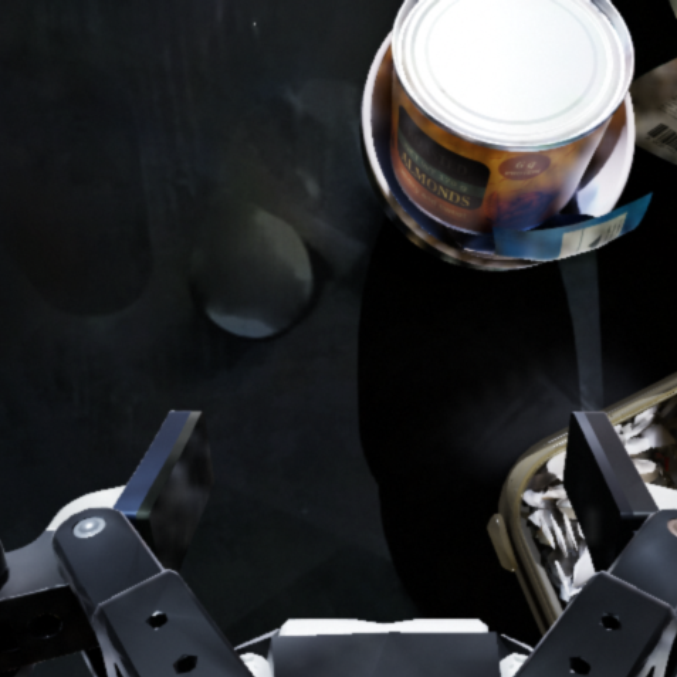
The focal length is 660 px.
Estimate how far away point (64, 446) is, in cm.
29.2
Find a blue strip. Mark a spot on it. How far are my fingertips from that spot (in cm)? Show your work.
Where the fingertips would meet: pixel (388, 416), depth ≈ 16.8 cm
Blue strip: pixel (525, 243), depth ≈ 25.0 cm
Forward = object depth − fingertip depth = 25.0 − 16.8 = 8.2 cm
Right of the fingertips ≈ 5.2 cm
Down from the fingertips ≈ -5.6 cm
Total distance = √(forward² + right² + down²) = √(8.2² + 5.2² + (-5.6)²) = 11.2 cm
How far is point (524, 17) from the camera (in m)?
0.24
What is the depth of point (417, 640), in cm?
9.2
